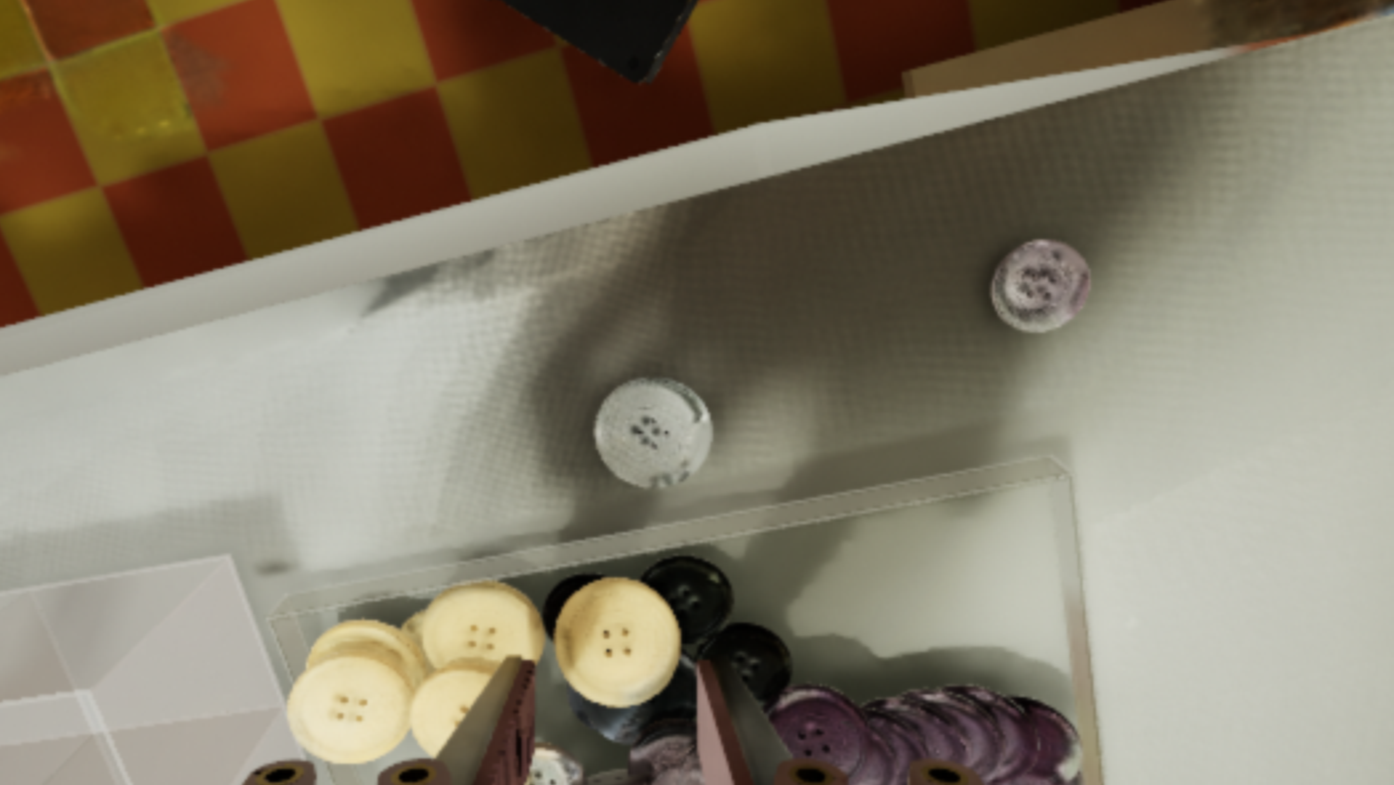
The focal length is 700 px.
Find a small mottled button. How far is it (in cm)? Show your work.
Pixel: (1073, 280)
Edges: (1005, 320), (1075, 250)
Size in the image = sqrt((1075 - 1005)^2 + (320 - 250)^2) = 99 px
Real size ≈ 2.0 cm
Depth = focal length * real size / size in the image = 700 * 2.0 / 99 = 14.1 cm
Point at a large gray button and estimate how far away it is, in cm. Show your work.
Pixel: (634, 397)
Edges: (595, 432), (712, 432)
Size in the image = 712 - 595 = 117 px
Real size ≈ 2.7 cm
Depth = focal length * real size / size in the image = 700 * 2.7 / 117 = 16.2 cm
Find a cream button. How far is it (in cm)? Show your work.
Pixel: (645, 666)
Edges: (572, 596), (662, 686)
Size in the image = sqrt((662 - 572)^2 + (686 - 596)^2) = 127 px
Real size ≈ 2.9 cm
Depth = focal length * real size / size in the image = 700 * 2.9 / 127 = 16.0 cm
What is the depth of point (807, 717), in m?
0.164
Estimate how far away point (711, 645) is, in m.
0.170
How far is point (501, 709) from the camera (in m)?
0.132
